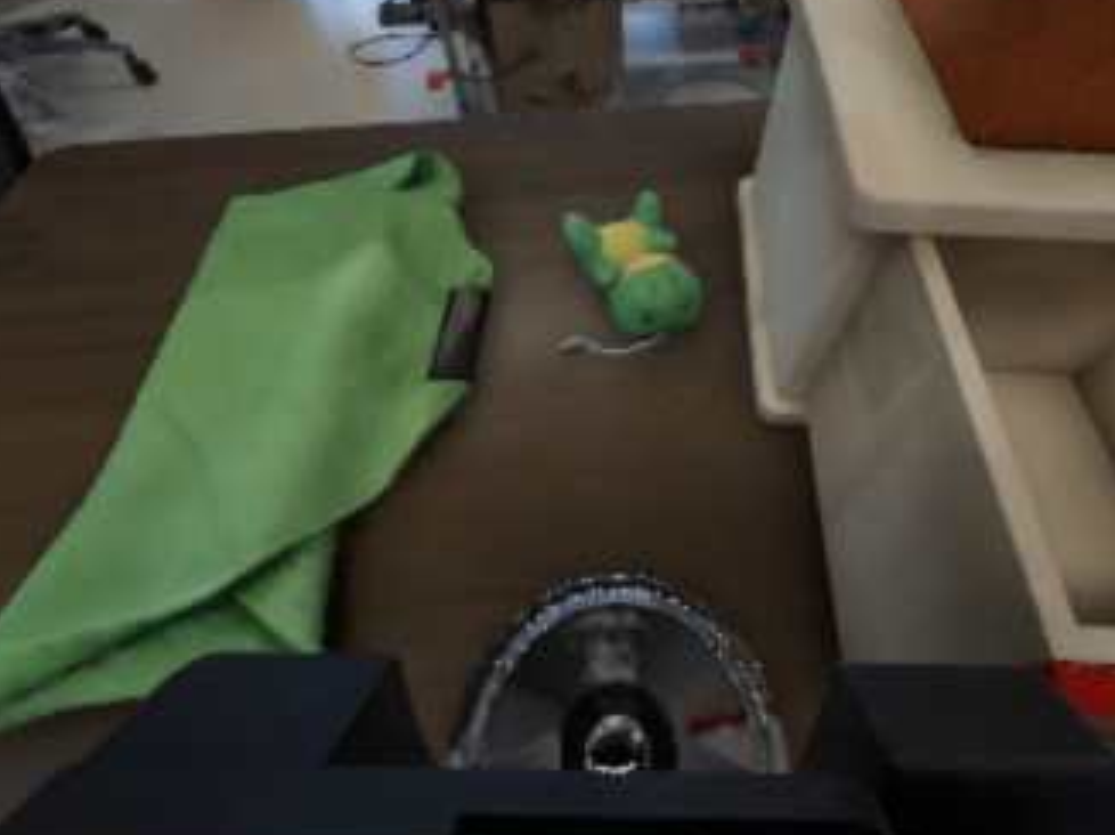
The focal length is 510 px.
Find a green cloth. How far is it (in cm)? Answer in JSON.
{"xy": [333, 378], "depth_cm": 19.1}
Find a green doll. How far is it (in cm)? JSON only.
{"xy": [631, 251], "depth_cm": 22.6}
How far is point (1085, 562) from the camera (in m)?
0.166
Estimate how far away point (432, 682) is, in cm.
15.8
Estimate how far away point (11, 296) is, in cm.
24.2
